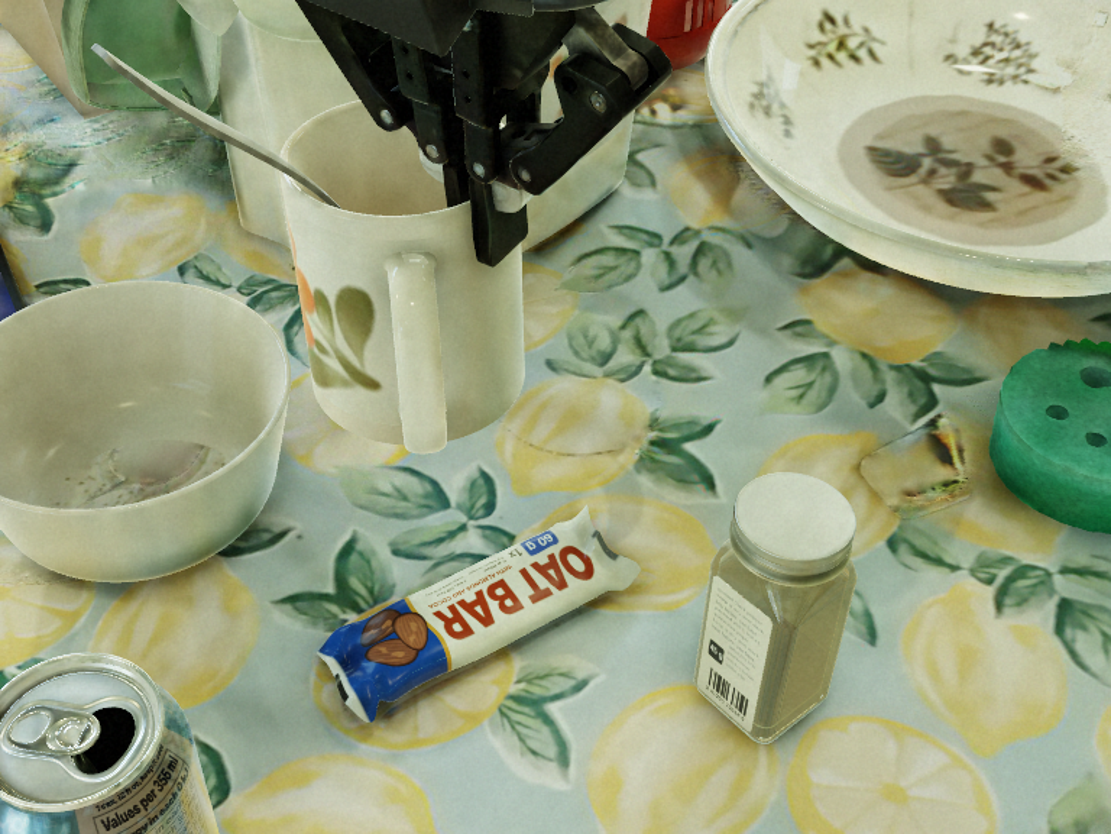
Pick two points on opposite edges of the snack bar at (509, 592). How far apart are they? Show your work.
Real size ≈ 12.9 cm
Edge pixels: (336, 684), (605, 543)
Size in pixels = √((605 - 336)² + (684 - 543)²) = 304 px
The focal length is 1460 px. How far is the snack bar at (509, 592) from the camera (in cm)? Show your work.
Depth = focal length × real size / size in pixels = 1460 × 12.9 / 304 = 62.0 cm
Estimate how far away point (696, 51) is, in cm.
93.0
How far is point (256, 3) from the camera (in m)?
0.585
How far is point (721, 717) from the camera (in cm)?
58.2
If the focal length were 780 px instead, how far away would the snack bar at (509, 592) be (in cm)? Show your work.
Depth = focal length × real size / size in pixels = 780 × 12.9 / 304 = 33.1 cm
